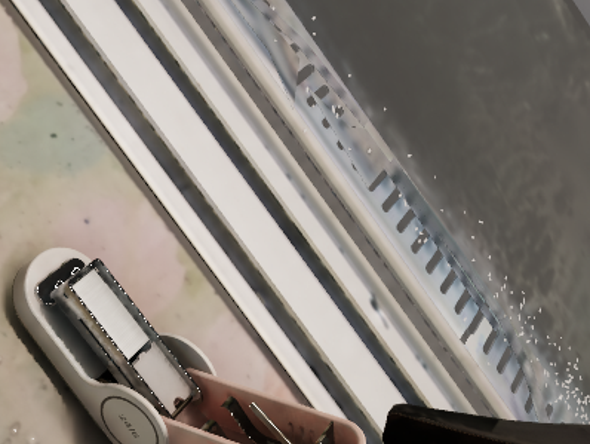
point (190,226) camera depth: 32.6 cm.
lens-to-point (313,438) distance: 26.3 cm.
3D dist point (313,438) to point (52,205): 10.6 cm.
depth gap point (218,187) vs point (286,403): 7.7 cm.
